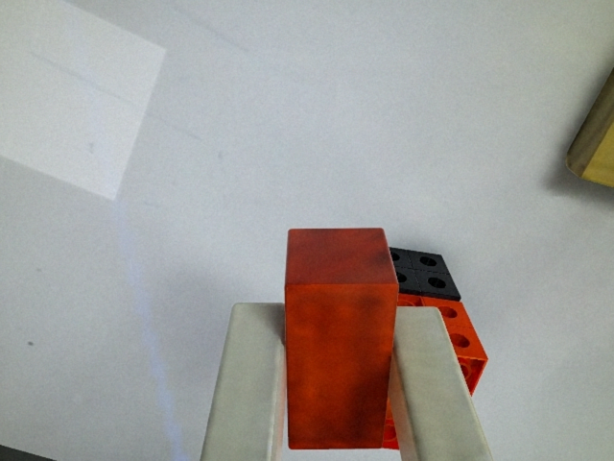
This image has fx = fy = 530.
far object the point at (34, 393) vs the point at (568, 52) - the point at (34, 393)
the smooth red block at pixel (326, 313) depth (from camera) - 13 cm
the point at (534, 272) camera distance - 28 cm
the point at (261, 106) distance to camera - 24 cm
lens-to-point at (527, 125) distance - 24 cm
depth of the point at (129, 122) - 24 cm
depth to the point at (386, 13) - 22 cm
